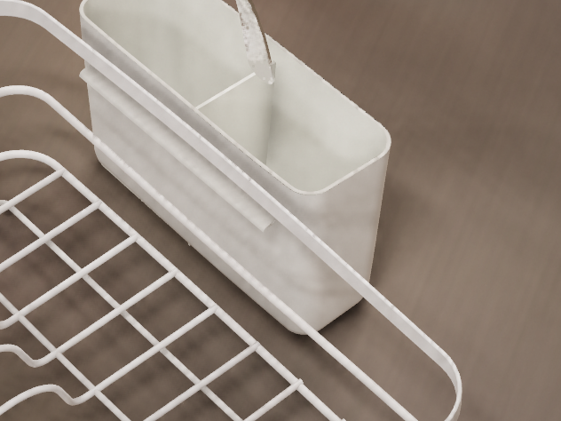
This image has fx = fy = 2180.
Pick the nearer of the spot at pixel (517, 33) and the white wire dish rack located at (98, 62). white wire dish rack located at (98, 62)
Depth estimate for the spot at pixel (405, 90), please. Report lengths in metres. 1.049
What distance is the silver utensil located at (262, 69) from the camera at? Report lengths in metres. 0.869
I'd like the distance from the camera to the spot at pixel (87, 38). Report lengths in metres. 0.946
